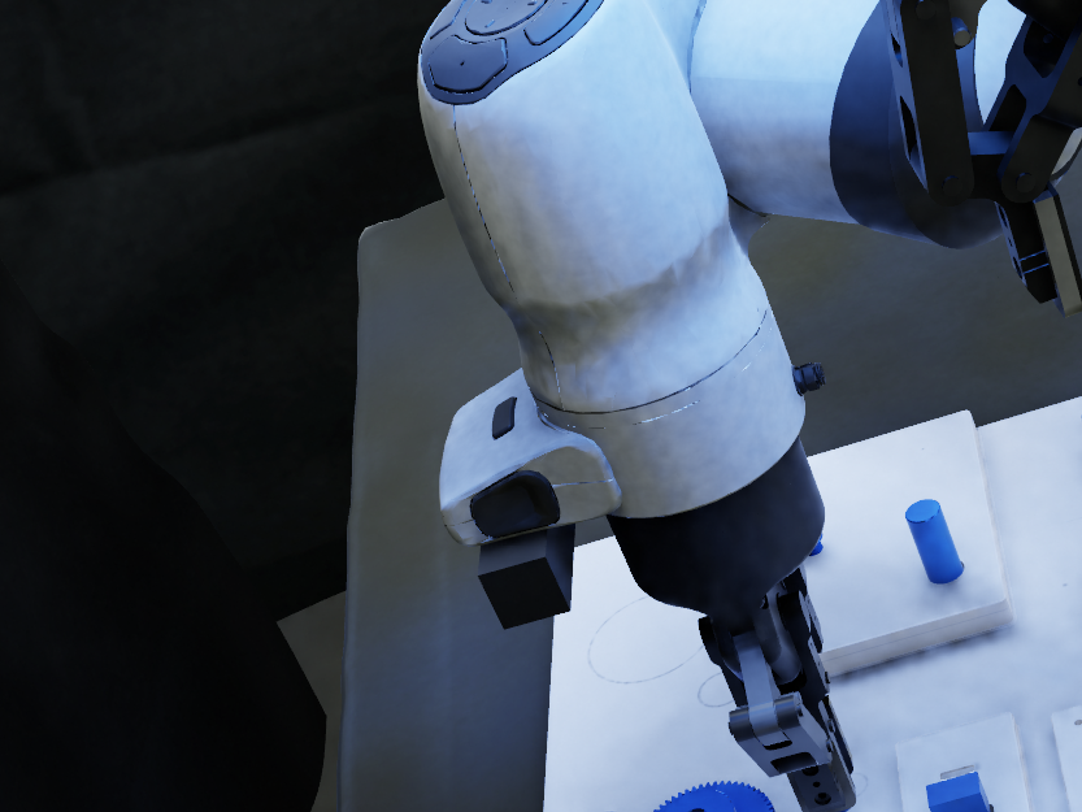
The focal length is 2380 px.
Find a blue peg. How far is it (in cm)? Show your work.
Position in the image: (929, 541)
Edges: (918, 500), (949, 581)
Apparent span = √((949 - 918)² + (581 - 500)²) = 87 px
True span ≈ 3.9 cm
Distance from the camera = focal length × true span / apparent span = 2380 × 3.9 / 87 = 106.7 cm
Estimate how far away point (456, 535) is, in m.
0.830
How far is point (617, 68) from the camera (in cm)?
73.6
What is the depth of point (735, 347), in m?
0.793
